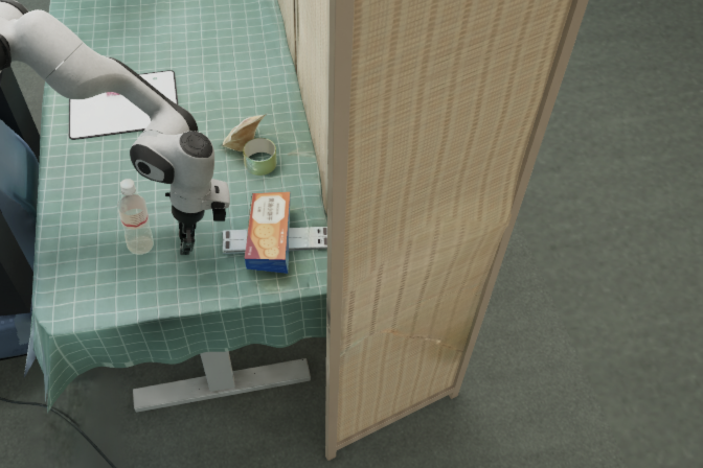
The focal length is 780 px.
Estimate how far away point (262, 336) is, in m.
1.889
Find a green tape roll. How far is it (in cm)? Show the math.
Position in the image: (258, 146)
Endpoints: (258, 138), (261, 175)
Span in pixels = √((261 − 258)² + (175 − 138)²) = 37 px
Physical span ≈ 10.1 cm
Depth = focal length × physical span / span in pixels = 780 × 10.1 / 37 = 212.9 cm
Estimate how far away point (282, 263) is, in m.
1.784
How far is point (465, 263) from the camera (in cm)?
178.1
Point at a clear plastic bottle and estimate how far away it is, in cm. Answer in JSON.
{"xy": [137, 224], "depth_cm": 177.8}
